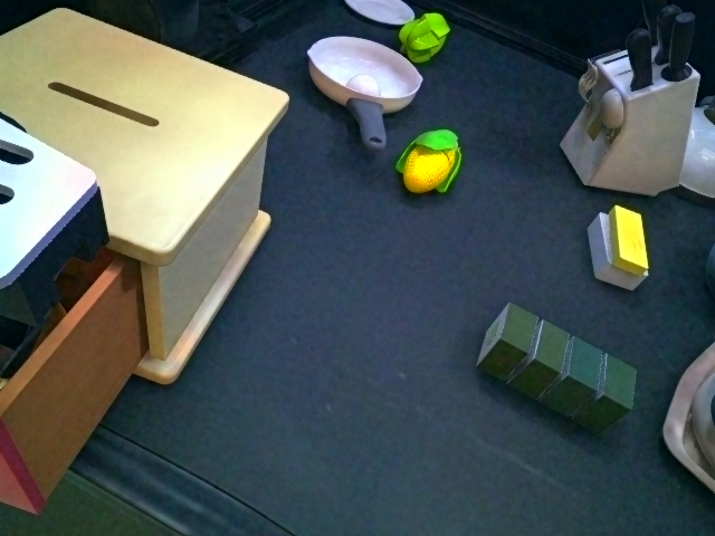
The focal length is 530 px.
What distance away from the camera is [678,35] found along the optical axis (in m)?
0.432

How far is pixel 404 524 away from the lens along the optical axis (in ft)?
0.906

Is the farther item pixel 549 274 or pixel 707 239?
pixel 707 239

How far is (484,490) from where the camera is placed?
300 mm

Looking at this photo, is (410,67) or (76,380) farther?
(410,67)

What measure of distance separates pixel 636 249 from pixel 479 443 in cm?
23.5

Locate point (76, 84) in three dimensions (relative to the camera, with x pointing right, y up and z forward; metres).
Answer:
(-0.144, 0.094, 0.269)

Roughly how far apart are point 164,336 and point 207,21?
13.63 inches

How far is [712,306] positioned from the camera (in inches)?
18.56

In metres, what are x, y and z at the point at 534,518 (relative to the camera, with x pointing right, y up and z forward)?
(0.100, -0.142, 0.296)

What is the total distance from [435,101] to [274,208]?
0.910 ft

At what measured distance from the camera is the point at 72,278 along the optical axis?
0.992 ft

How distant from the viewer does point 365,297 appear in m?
0.373

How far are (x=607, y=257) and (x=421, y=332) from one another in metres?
0.192

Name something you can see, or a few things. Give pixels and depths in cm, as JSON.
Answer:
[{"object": "white knife block", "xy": [658, 165], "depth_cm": 53.1}, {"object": "white pan", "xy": [358, 58], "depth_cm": 58.4}, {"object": "dark green block", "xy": [611, 408], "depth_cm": 32.4}, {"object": "green toy", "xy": [417, 48], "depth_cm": 62.1}]

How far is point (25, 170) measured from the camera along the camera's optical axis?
13.7 centimetres

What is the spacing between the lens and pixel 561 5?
720mm

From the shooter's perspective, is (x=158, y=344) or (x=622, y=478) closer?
(x=158, y=344)
